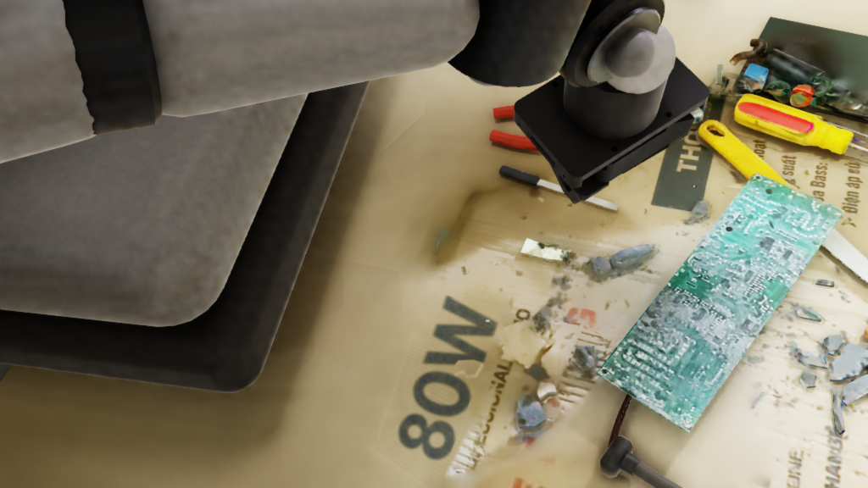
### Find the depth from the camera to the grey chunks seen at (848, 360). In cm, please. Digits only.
51.9

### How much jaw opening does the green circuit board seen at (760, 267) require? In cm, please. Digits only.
7.1

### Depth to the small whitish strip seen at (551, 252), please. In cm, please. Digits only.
61.7

